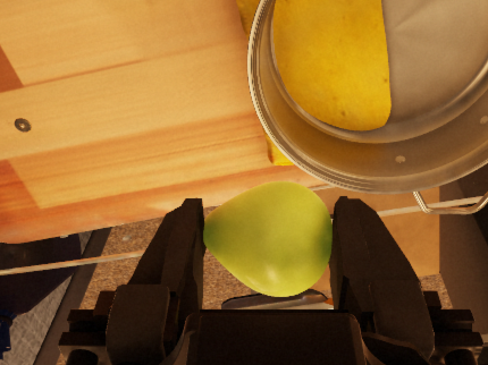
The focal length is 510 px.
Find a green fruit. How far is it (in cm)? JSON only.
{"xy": [276, 253], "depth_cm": 13.6}
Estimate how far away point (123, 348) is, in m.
0.111
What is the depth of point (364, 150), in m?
0.201
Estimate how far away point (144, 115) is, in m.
0.209
